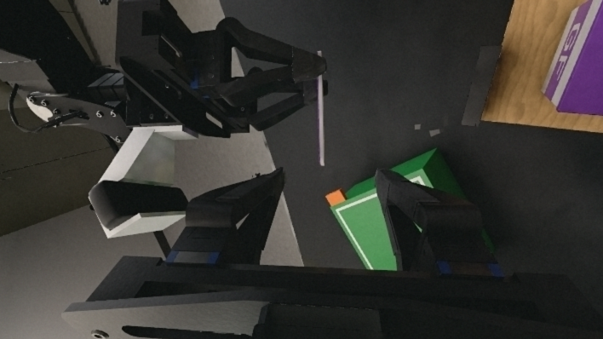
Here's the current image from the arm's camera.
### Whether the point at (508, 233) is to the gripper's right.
yes

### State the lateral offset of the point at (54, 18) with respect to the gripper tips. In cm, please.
My estimate is 21.2 centimetres to the left.

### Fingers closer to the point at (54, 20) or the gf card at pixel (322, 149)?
closer: the gf card at pixel (322, 149)

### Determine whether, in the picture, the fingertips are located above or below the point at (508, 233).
In the picture, the fingertips are above the point at (508, 233).

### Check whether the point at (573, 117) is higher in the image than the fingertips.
Yes.

